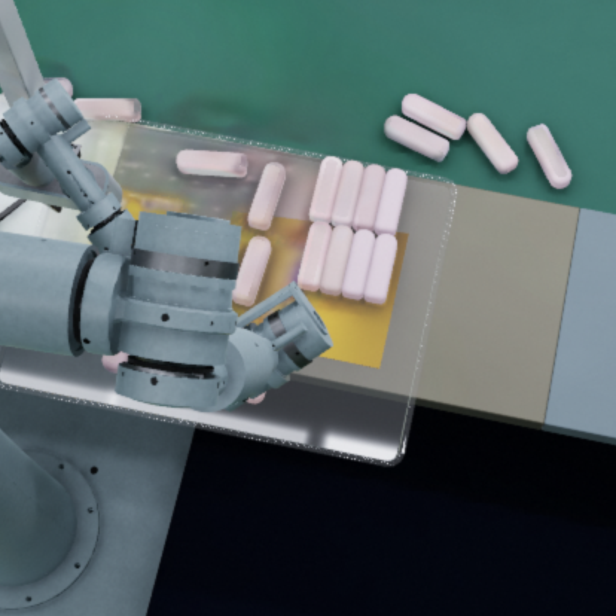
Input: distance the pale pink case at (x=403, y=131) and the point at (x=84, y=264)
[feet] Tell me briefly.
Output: Somewhere around 2.8 feet.
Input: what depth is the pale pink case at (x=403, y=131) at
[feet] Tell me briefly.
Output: 6.1 feet or so.
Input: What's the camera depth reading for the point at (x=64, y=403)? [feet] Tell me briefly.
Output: Its depth is about 7.0 feet.
